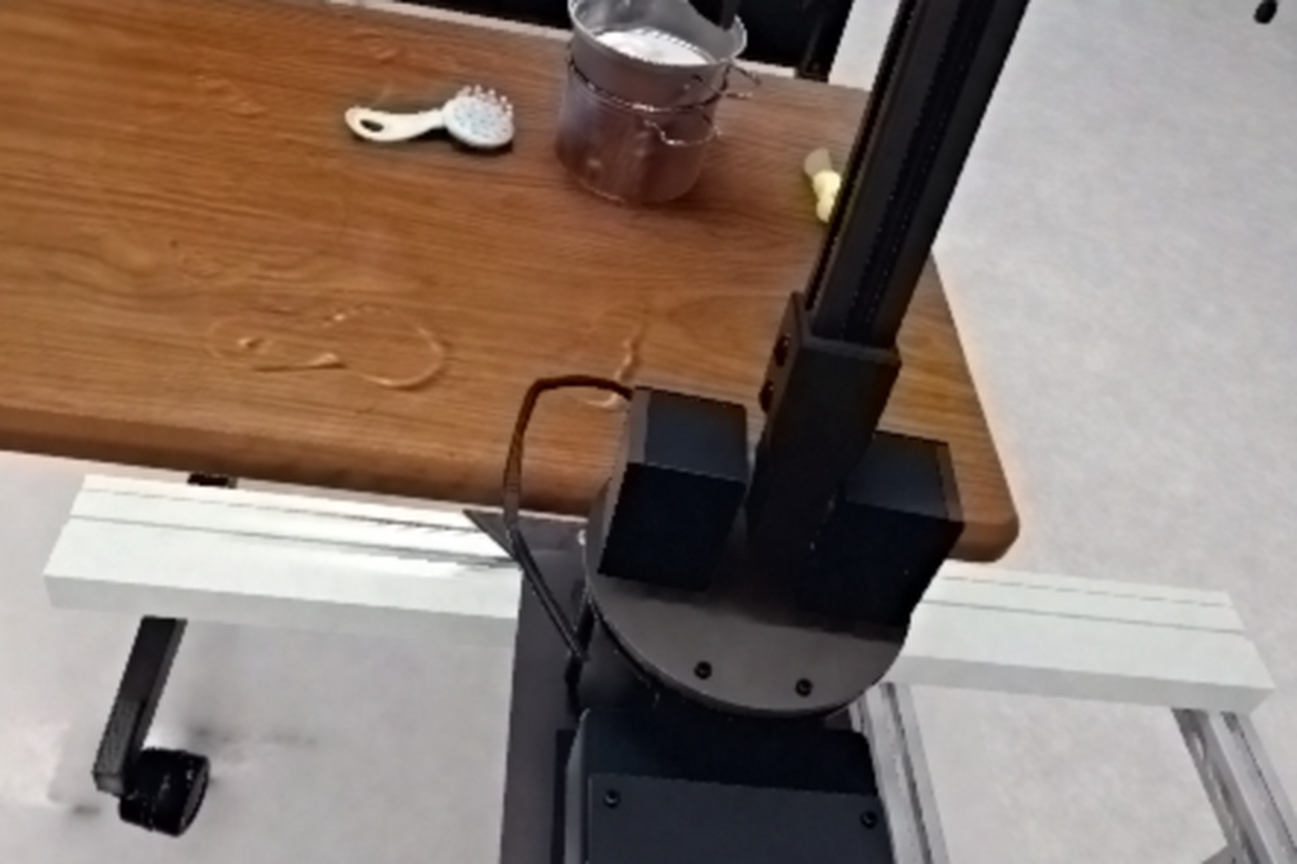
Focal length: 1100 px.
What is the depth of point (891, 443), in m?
0.307
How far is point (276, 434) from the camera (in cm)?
48.4
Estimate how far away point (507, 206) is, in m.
0.629
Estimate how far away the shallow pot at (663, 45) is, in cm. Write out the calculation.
Actual size ≈ 9.7 cm
Edge pixels: (573, 33), (743, 52)
Size in the image = sqrt((743 - 573)^2 + (52 - 33)^2) = 171 px
Depth = focal length * actual size / size in the image = 1100 * 9.7 / 171 = 62.4 cm
